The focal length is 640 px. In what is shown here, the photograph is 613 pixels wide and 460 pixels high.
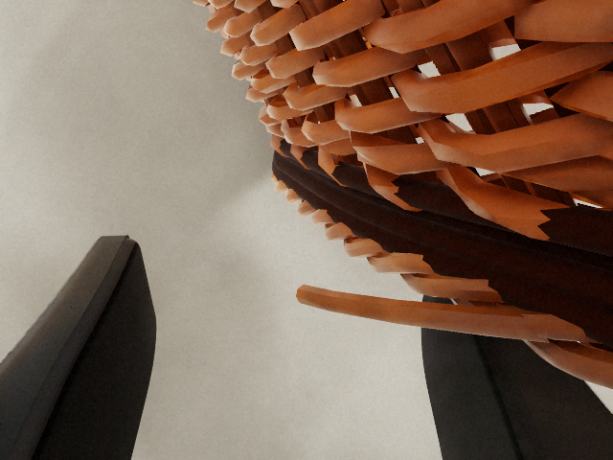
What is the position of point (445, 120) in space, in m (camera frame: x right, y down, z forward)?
(0.014, -0.011, 0.065)

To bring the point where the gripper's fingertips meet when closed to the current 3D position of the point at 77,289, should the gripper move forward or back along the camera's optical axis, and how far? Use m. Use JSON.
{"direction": "back", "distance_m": 0.017}

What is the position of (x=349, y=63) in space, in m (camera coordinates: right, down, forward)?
(0.005, -0.018, 0.070)

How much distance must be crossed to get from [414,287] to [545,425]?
0.02 m

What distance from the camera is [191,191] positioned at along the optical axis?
191mm

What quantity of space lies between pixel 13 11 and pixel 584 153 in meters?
0.23

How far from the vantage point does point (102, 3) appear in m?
0.22

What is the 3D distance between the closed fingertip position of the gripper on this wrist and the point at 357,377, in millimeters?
73

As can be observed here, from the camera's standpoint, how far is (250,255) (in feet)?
0.59

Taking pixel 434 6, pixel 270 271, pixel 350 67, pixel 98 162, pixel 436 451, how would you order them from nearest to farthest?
pixel 434 6
pixel 350 67
pixel 436 451
pixel 270 271
pixel 98 162

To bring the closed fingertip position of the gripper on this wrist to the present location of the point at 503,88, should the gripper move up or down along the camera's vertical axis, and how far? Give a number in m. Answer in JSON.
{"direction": "up", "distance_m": 0.017}

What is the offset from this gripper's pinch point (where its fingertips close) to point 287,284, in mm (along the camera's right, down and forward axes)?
(-2, 8, 75)

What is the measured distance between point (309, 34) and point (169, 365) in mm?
131

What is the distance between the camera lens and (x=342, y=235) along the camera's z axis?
0.10 metres

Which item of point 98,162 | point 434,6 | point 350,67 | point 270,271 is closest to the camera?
point 434,6

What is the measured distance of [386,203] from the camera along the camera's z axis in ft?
0.28

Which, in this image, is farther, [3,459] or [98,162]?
[98,162]

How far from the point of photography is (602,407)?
0.218 ft

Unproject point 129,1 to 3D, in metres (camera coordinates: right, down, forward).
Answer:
(-0.059, -0.076, 0.215)

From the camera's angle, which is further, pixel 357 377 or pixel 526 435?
pixel 357 377

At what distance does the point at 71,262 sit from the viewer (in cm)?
19.6

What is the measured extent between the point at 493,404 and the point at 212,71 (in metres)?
0.15

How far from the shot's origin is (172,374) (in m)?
0.18

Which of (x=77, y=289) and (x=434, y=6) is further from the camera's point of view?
(x=77, y=289)

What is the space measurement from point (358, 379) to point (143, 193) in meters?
0.09

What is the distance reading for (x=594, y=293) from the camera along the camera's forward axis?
48 millimetres

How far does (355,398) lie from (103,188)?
10.1 cm
